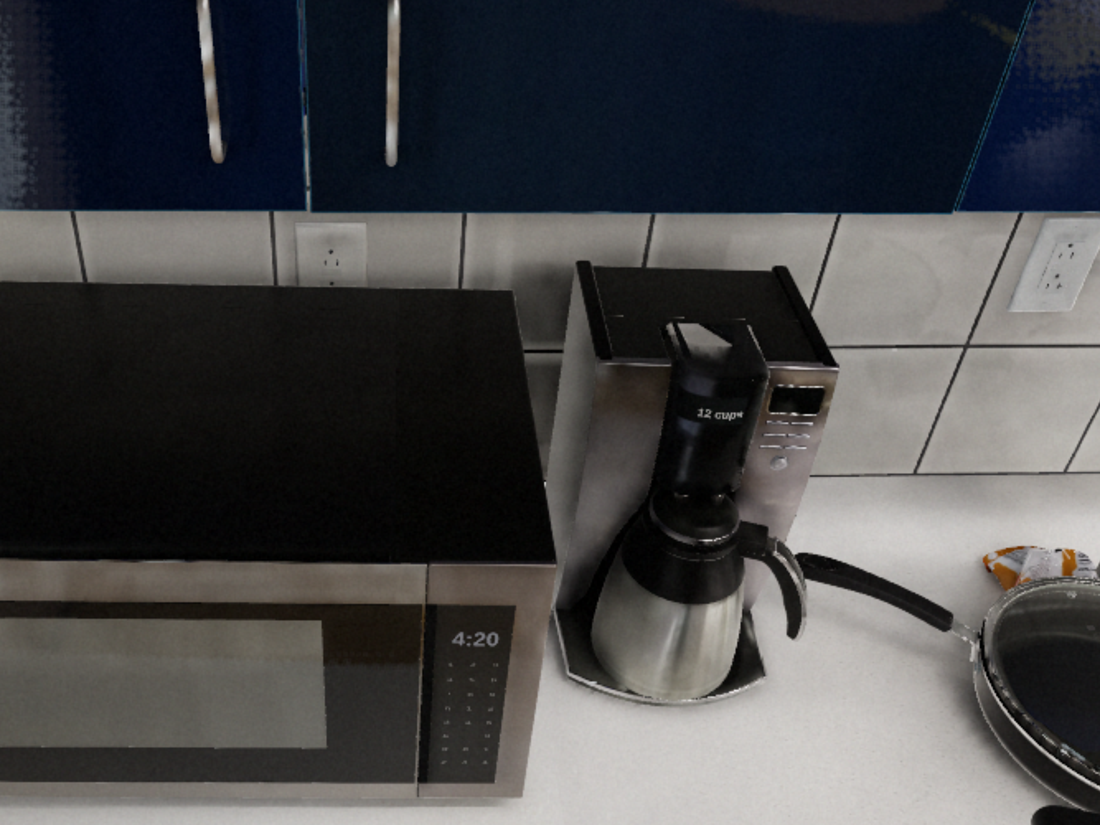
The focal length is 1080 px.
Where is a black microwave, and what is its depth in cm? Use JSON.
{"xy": [155, 634], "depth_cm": 83.4}
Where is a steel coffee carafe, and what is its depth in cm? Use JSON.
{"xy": [695, 601], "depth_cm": 101.2}
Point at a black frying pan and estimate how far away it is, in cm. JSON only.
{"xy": [1039, 763], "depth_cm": 101.1}
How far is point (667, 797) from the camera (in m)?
1.013
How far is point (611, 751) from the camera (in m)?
1.051
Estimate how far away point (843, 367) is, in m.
1.277
